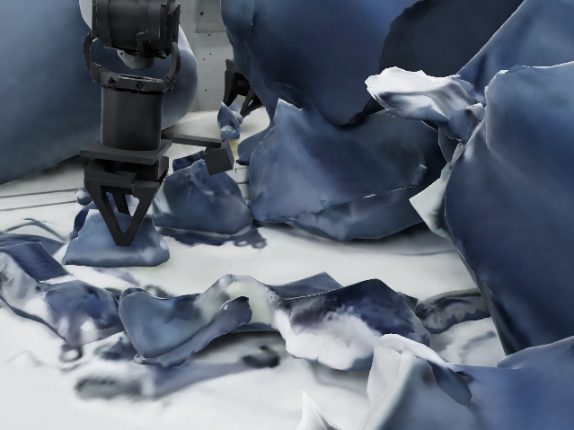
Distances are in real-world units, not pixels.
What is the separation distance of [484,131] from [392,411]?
0.708 feet

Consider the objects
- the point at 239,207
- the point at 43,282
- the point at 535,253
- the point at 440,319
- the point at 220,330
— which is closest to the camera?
the point at 535,253

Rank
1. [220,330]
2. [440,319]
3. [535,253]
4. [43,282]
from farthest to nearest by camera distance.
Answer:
[43,282]
[440,319]
[220,330]
[535,253]

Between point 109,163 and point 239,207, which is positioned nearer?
point 109,163

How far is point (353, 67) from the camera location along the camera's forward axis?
50.5 cm

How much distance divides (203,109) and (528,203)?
3.304ft

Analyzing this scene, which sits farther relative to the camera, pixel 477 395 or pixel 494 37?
pixel 494 37

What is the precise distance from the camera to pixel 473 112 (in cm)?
36.9

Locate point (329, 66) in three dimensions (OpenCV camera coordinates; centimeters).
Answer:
(4.8, -16.9, 52.9)

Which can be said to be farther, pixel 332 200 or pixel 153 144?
pixel 332 200

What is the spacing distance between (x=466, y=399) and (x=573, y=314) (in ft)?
0.345

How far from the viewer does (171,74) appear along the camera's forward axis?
16.90 inches

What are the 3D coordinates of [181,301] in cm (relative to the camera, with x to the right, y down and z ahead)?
(-8.7, 7.1, 38.0)

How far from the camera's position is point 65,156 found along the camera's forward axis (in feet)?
2.453

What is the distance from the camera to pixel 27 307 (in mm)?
407

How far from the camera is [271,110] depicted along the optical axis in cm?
68.1

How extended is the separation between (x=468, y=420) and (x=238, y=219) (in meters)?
0.368

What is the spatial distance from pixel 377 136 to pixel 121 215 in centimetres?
29.3

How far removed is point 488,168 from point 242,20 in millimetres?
353

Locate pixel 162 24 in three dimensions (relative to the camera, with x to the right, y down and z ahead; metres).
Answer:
(-0.109, -0.166, 0.402)

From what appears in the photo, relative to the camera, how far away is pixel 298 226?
0.555 metres

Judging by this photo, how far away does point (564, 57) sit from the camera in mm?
373

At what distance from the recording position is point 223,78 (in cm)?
119.8
